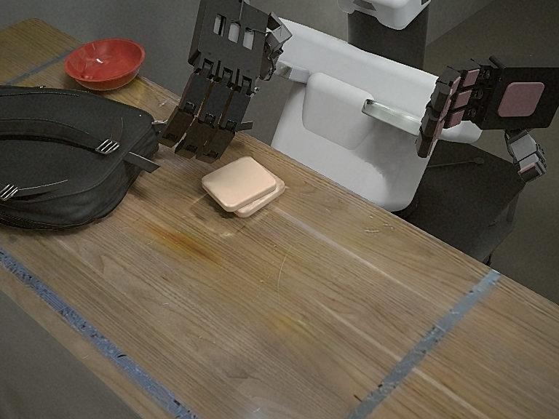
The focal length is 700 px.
For this image, determine the depth of the red bowl @ (97, 70). Measure in feet. No need to be exact. Number only.
5
Guess how far pixel (494, 110) is from the lens. Measure in feet. No need to be exact. Number only.
3
What is the Euclidean distance between the red bowl @ (97, 70) and pixel (494, 110) in feet? No need to be exact. Number only.
3
Of the two, pixel (119, 164) and pixel (362, 129), which one is farther back?
pixel (362, 129)
In this picture, how far from the camera is pixel (219, 1) in feet? No need to be exact. Number only.
4
Could you work out the distance between pixel (311, 41) and pixel (540, 169) in feet? No need to be exact. Number only.
2
Work out how far pixel (311, 41) is from the camera's viewpoint. Measure in feet. No need to be exact. Number only.
5
From pixel (119, 164), how far is pixel (362, 129) in feet? No need to be exact. Number only.
2
